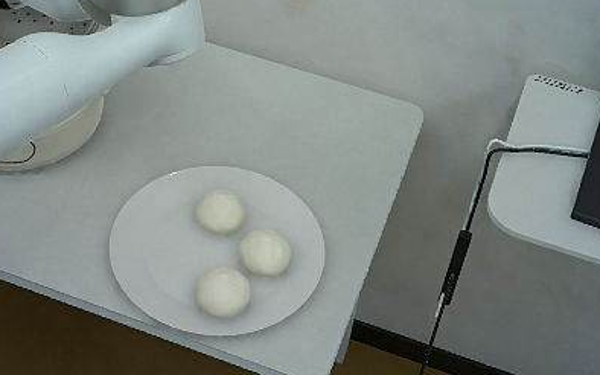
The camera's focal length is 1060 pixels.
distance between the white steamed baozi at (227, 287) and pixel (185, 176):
0.25m
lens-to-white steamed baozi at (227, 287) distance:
1.46m
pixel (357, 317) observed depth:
2.35m
